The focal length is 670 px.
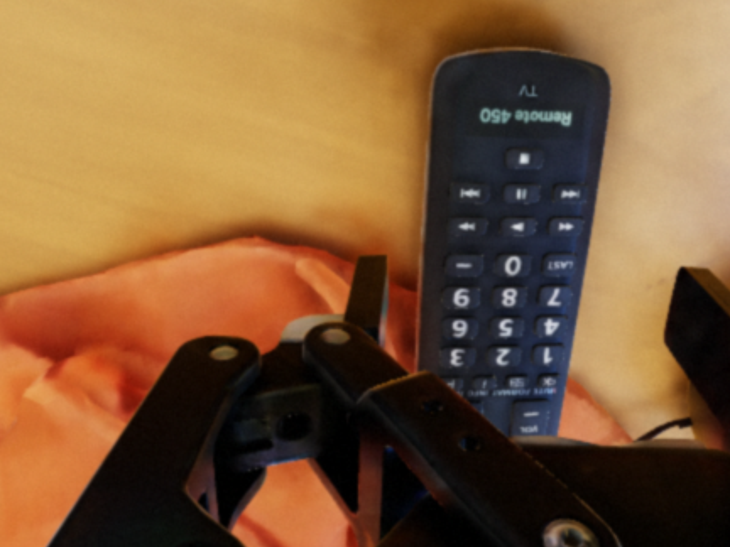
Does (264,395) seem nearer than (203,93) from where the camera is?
Yes

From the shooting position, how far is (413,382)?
0.324 feet

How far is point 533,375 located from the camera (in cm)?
21.4

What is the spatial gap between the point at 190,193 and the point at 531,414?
0.133 meters

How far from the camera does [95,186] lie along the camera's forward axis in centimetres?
22.2

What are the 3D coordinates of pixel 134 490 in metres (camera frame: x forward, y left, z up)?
(0.085, 0.028, -0.026)

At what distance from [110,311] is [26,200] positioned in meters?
0.046

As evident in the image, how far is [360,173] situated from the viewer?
21.3 cm

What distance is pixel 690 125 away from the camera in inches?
7.72

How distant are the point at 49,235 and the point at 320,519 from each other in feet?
0.431

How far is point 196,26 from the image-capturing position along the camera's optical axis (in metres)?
0.189

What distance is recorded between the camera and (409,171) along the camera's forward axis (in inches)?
8.33

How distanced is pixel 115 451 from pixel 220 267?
14.1 centimetres

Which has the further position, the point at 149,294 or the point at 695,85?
the point at 149,294

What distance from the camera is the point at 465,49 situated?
18.8 centimetres

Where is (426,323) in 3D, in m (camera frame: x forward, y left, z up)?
(0.206, -0.019, -0.015)

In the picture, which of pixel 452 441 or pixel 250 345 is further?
pixel 250 345
